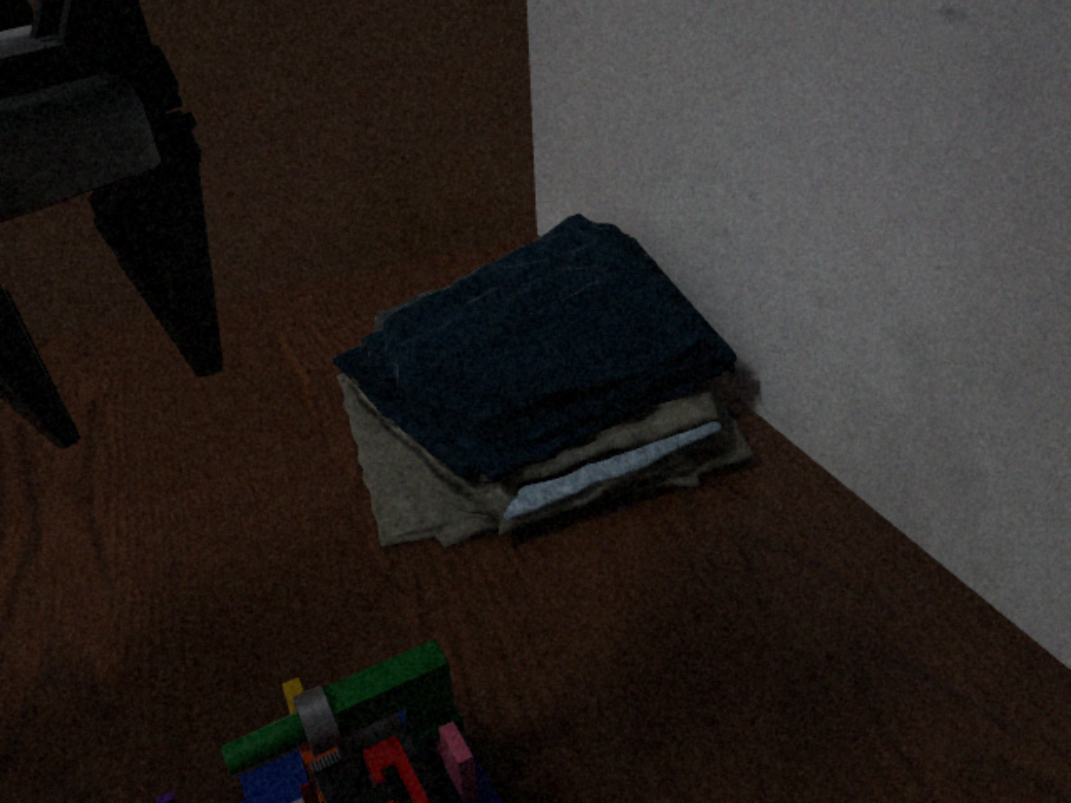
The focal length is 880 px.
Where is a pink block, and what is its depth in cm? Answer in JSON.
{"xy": [452, 756], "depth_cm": 43.2}
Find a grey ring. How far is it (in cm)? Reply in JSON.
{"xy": [318, 703], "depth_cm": 41.7}
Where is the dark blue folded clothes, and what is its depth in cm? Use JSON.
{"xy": [452, 360], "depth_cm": 73.7}
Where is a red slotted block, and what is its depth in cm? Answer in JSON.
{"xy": [394, 750], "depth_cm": 42.7}
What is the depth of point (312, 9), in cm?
92.9
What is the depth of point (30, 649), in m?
0.593
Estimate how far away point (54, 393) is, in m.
0.268
